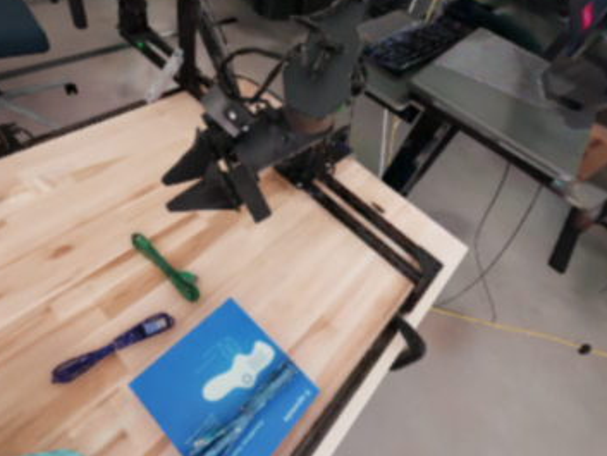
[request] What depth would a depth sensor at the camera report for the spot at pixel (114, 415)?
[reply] 0.431 metres
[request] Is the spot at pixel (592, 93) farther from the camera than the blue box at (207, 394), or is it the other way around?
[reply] the spot at pixel (592, 93)
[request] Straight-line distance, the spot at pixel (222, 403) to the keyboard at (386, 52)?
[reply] 1.008 metres
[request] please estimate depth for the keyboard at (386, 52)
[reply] 1.003 metres
